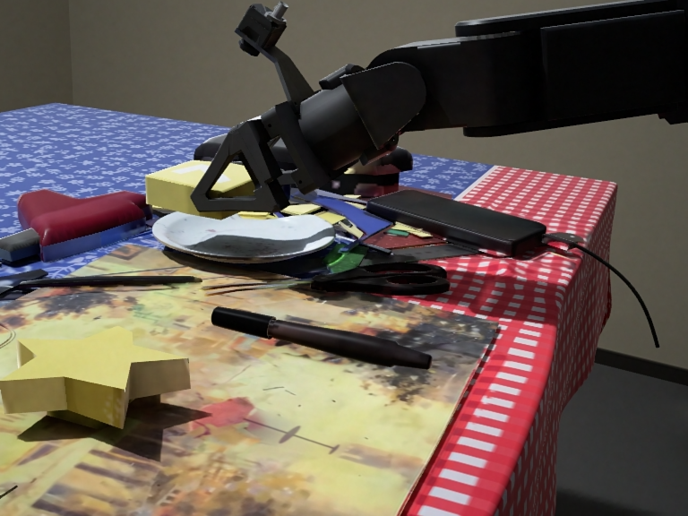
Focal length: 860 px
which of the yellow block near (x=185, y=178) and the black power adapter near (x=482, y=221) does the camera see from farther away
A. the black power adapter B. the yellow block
A
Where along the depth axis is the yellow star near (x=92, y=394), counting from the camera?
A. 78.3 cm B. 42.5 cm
B
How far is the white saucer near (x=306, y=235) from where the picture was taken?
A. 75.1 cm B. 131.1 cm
A
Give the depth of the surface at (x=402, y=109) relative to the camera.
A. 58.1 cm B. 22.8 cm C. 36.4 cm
A
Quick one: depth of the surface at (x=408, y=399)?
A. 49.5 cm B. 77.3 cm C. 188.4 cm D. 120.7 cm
A
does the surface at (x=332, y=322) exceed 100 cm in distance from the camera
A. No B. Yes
A
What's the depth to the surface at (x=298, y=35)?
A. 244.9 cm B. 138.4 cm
A
